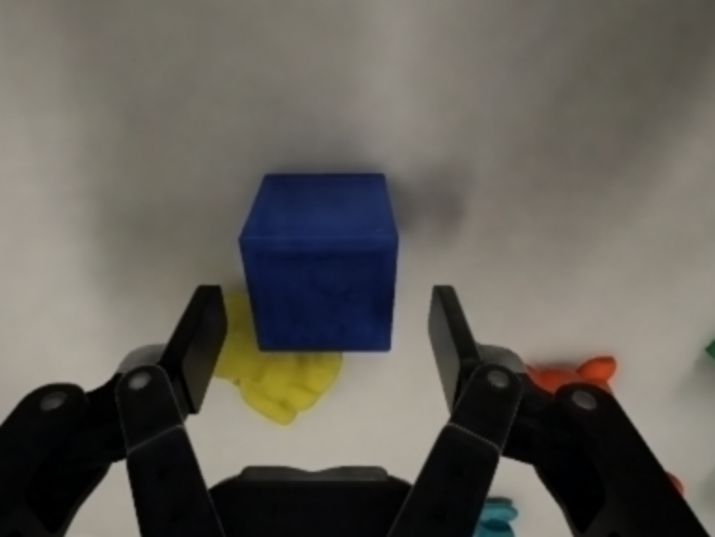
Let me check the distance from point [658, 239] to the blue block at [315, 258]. 17.4 cm.
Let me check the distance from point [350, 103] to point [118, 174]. 10.6 cm.
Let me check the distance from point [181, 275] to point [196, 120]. 8.2 cm.
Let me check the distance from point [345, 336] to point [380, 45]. 11.0 cm.
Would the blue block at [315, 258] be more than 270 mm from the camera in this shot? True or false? False.
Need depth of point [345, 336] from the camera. 15.8 cm.
